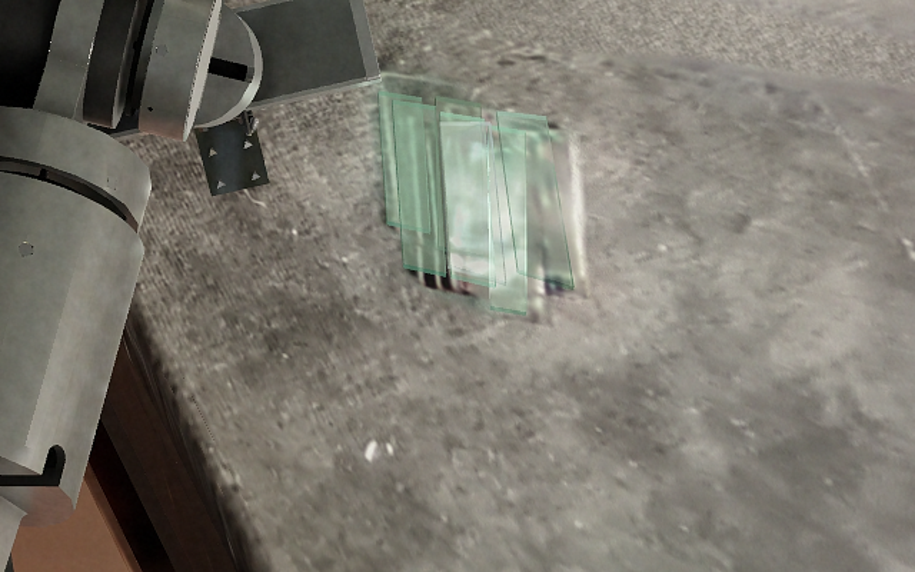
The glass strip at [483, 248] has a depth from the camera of 155 centimetres.
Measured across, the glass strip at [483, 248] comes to 3 centimetres.
